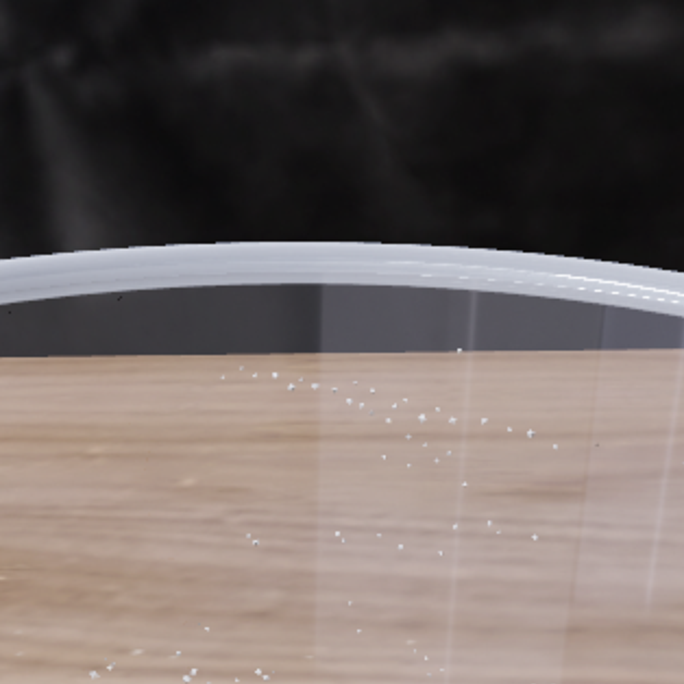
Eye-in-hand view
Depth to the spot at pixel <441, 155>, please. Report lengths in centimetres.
45.5 centimetres

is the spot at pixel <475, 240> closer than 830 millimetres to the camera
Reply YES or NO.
YES

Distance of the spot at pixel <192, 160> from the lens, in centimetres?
46.5 centimetres

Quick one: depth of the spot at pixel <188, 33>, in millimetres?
452 millimetres

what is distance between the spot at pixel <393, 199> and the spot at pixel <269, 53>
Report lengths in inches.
2.0 inches

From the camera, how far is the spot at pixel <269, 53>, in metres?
0.451 metres

